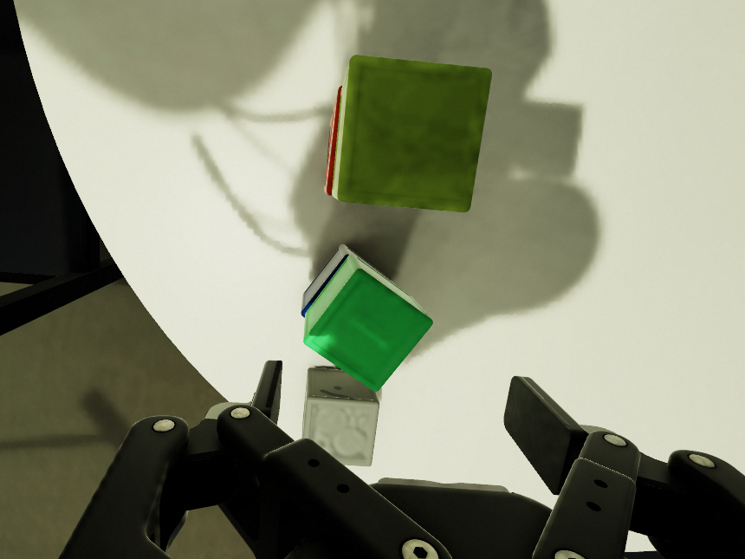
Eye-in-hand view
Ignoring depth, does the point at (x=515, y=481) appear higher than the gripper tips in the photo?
no
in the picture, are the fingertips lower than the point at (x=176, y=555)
no
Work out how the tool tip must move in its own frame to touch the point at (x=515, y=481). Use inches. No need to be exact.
6 to the right; 7 down; 6 forward
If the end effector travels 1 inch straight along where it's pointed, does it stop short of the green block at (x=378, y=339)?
yes
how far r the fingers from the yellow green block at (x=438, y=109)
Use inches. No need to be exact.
4
